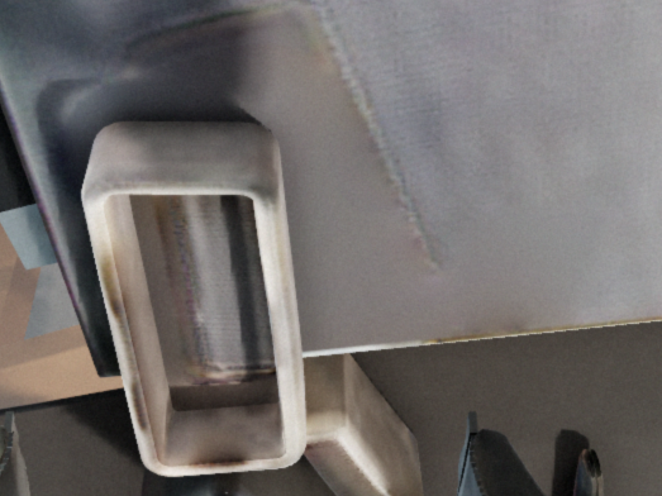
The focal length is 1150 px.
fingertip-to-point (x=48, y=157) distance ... 5.8 centimeters
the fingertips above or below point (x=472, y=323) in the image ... Below
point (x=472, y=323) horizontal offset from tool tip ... Right 3.7 centimeters
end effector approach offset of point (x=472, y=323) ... 4.8 centimeters
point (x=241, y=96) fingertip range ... 5.3 centimeters
